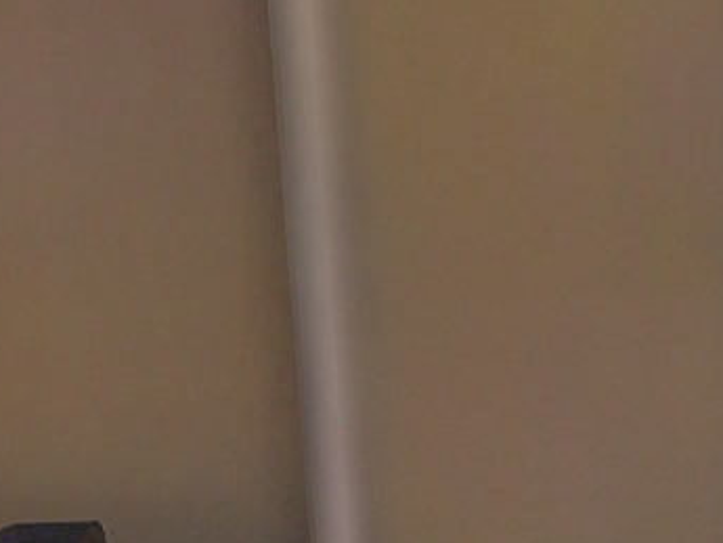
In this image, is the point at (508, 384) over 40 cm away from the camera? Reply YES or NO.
NO.
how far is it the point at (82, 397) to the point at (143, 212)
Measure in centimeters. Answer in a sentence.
The straight-line distance between the point at (82, 397) and the point at (143, 212) is 2.4 cm.
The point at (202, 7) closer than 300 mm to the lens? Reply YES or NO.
YES.
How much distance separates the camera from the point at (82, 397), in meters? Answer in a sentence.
In camera coordinates, the point at (82, 397) has a depth of 0.227 m.
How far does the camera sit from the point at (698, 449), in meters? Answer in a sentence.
The estimated depth of the point at (698, 449) from the camera is 0.201 m.
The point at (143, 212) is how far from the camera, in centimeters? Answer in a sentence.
From the viewpoint of this photo, the point at (143, 212) is 21.9 cm away.
